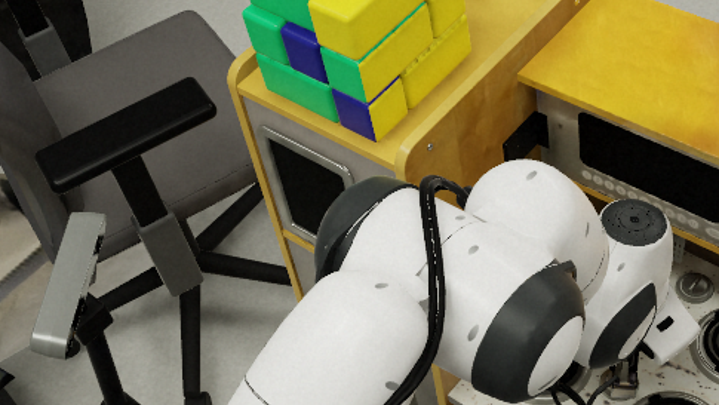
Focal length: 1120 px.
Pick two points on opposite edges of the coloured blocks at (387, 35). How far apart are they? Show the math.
Real size ≈ 24.0 cm
Opposite edges: (249, 35), (469, 35)
Size in the image = 469 - 249 = 220 px
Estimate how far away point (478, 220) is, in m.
0.84
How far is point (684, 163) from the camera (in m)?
1.23
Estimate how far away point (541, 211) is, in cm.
85.6
